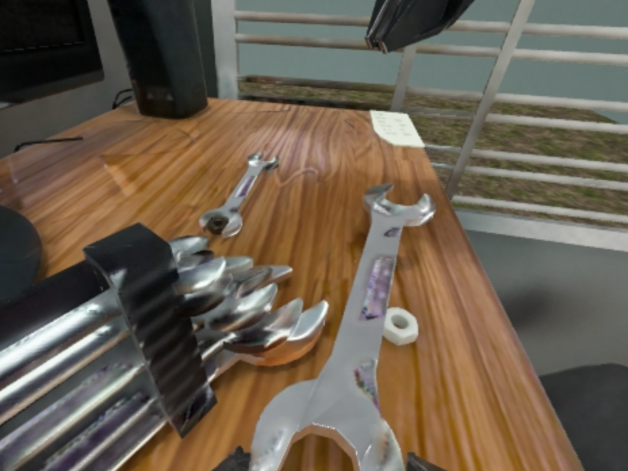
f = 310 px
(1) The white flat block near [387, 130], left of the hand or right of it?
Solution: Should be right.
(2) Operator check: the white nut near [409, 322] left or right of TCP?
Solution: Right, that's it.
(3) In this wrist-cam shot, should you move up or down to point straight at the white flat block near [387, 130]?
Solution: Direction: up.
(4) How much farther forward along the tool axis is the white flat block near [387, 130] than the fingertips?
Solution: It's 0.304 meters.
